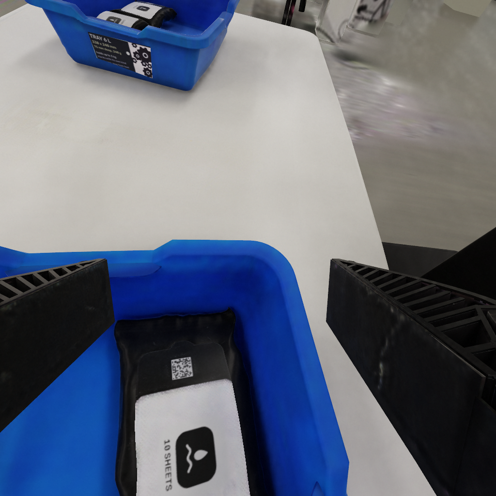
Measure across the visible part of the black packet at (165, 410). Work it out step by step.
Actual size ≈ 7.5 cm
Endpoints: (118, 416), (252, 401)
Size in the image = sqrt((252 - 118)^2 + (416 - 401)^2) = 135 px
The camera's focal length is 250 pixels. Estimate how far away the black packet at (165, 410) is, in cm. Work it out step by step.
Depth = focal length * actual size / size in the image = 250 * 7.5 / 135 = 13.9 cm
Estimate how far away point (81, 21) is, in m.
0.31
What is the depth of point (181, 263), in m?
0.15
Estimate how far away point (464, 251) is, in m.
0.61
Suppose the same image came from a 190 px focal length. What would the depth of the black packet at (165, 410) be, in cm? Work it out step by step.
Depth = focal length * actual size / size in the image = 190 * 7.5 / 135 = 10.6 cm
